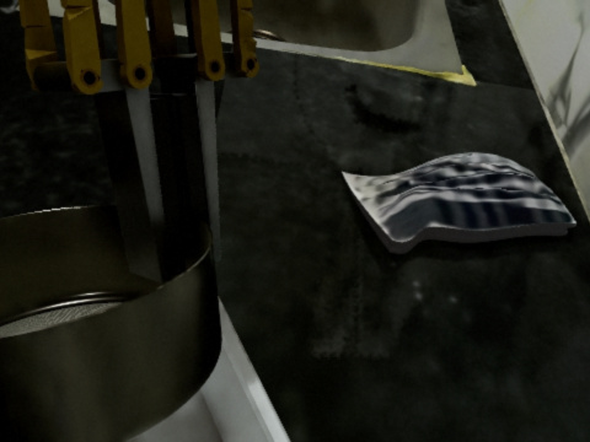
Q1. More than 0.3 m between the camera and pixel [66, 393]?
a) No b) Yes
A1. a)

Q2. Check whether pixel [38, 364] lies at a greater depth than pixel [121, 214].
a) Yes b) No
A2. b)

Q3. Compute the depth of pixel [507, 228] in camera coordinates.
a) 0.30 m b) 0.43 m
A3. b)

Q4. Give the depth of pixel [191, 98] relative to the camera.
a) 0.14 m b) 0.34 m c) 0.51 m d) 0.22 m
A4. d)

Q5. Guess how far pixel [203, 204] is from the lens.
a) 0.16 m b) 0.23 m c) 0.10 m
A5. b)

